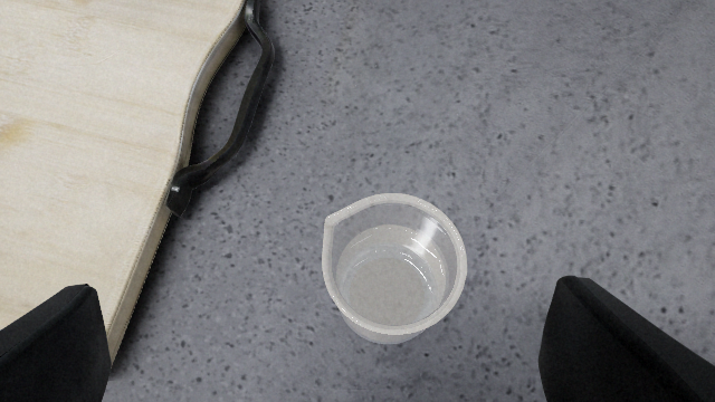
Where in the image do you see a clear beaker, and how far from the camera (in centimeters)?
[402, 270], 21.5 centimeters

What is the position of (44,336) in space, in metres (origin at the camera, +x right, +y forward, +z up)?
(-0.046, 0.083, -0.020)

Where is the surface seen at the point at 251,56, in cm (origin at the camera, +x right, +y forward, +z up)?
(-5.4, 28.6, 7.4)

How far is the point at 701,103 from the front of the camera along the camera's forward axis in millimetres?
276

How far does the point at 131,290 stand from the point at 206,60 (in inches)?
4.36

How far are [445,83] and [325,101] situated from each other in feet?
0.199

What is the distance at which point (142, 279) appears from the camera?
23.9 cm

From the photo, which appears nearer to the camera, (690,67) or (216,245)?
(216,245)

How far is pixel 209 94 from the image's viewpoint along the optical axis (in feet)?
0.914

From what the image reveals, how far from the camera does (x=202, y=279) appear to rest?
24.6cm

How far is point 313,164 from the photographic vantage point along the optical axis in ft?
0.870

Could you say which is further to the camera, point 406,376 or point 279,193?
point 279,193

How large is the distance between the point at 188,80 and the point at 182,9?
0.134ft

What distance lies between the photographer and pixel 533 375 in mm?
232

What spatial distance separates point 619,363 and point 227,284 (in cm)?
19.3

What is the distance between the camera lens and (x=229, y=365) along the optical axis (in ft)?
0.767

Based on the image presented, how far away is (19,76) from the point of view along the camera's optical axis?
26.1 cm
